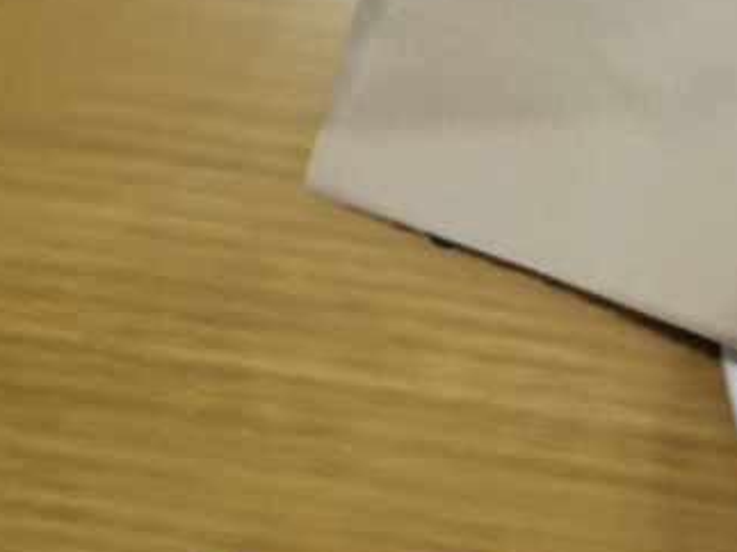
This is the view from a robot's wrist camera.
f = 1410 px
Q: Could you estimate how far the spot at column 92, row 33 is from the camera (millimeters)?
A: 292 millimeters
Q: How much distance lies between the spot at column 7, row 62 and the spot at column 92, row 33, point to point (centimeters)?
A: 1.8 centimeters
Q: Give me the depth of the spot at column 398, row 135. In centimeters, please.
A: 28.1 centimeters
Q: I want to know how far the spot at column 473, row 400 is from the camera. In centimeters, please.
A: 28.0 centimeters
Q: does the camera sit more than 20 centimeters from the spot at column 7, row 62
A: Yep
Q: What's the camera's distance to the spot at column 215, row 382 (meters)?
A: 0.288 meters
